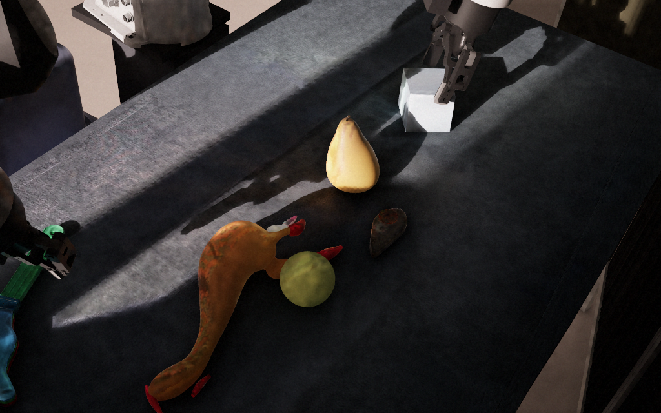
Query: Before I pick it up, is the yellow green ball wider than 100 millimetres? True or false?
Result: False
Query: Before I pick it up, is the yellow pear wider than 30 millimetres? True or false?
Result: True
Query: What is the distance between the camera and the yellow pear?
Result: 1036 millimetres
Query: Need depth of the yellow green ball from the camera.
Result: 888 millimetres
